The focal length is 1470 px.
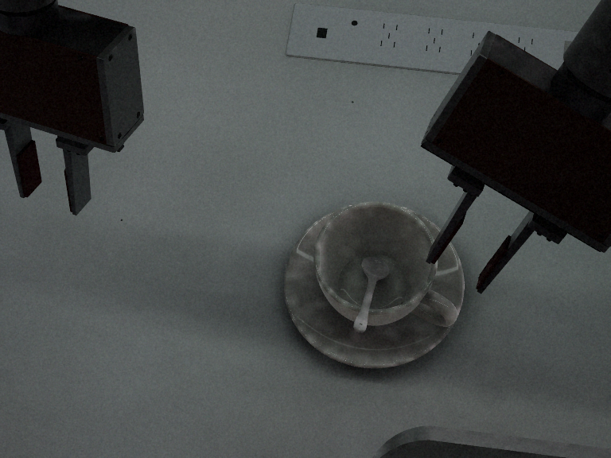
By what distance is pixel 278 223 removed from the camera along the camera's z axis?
4.158ft

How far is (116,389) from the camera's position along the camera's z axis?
3.962ft

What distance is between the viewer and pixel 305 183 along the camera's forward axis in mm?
1283

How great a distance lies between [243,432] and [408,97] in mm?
343

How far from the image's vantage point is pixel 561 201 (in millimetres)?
1023

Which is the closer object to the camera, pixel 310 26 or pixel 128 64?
pixel 128 64

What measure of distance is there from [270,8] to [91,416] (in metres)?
0.419

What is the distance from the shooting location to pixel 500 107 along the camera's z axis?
0.999m

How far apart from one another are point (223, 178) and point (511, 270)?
10.36 inches

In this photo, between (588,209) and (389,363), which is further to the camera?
(389,363)

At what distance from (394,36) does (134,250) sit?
31.1 cm

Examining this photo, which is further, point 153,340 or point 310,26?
point 310,26

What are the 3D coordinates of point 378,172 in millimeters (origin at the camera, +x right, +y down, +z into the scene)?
(64, -50, 1285)

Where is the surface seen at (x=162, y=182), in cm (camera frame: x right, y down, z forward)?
(-12.5, -4.1, 128.9)

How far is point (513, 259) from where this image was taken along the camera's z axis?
49.00 inches

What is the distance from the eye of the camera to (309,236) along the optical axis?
124.0 centimetres

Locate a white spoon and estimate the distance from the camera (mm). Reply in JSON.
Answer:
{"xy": [378, 272], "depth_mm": 1214}

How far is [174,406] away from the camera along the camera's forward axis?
3.934 ft
